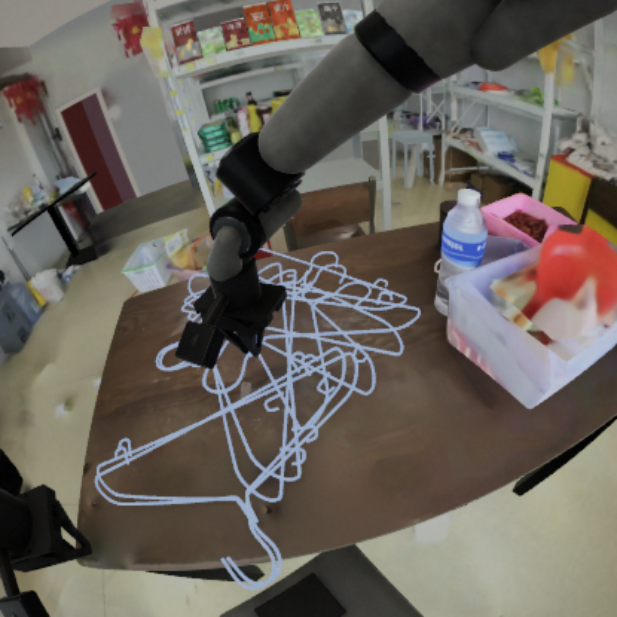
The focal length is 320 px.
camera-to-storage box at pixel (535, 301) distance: 14.9 inches.
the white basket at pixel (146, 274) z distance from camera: 78.1 inches.
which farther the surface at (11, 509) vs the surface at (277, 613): The surface at (277, 613).
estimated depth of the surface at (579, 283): 14.4 inches.
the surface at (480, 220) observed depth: 15.7 inches.
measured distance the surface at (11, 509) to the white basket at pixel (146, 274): 81.2 inches.
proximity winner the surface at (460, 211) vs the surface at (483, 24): The surface at (483, 24).
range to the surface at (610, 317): 15.8 inches.
